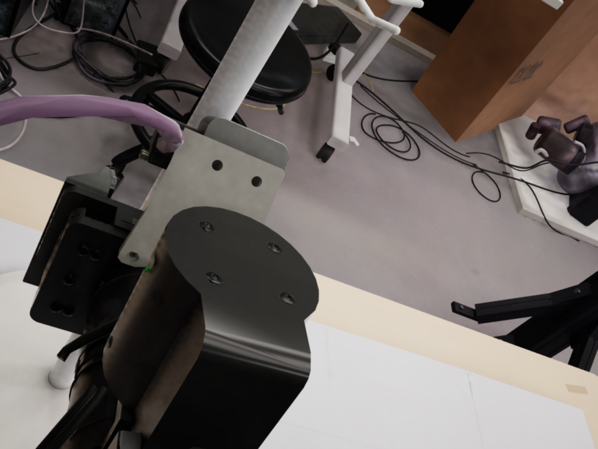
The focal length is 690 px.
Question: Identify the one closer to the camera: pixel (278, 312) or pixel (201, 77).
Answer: pixel (278, 312)

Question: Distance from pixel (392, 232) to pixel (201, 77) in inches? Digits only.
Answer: 29.0

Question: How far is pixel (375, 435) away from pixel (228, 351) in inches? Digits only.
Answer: 21.5

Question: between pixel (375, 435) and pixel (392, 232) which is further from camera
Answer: pixel (392, 232)

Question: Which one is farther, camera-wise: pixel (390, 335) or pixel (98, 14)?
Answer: pixel (98, 14)

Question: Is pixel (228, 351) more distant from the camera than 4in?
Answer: Yes

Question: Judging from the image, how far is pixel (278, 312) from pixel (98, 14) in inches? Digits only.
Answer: 71.6

